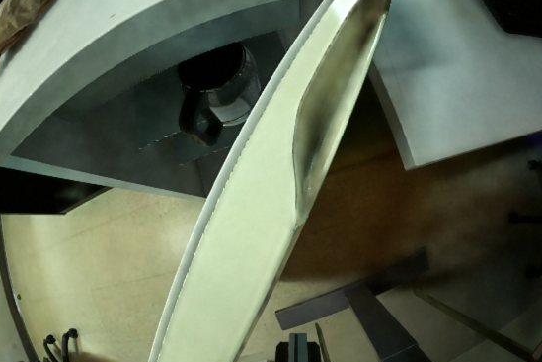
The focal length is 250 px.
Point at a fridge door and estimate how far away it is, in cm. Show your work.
Pixel: (306, 114)
Opposite edges: (215, 181), (304, 223)
Apparent size = sqrt((304 - 215)^2 + (223 - 181)^2) = 98 px
Actual size: about 4.9 cm
Depth = focal length * actual size / apparent size = 250 * 4.9 / 98 = 12.5 cm
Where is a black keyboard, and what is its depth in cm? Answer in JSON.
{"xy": [501, 12], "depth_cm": 23.1}
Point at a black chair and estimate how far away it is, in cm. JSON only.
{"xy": [532, 272], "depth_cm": 85.0}
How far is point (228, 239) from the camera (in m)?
0.108
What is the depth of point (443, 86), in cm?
24.3
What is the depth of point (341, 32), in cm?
11.9
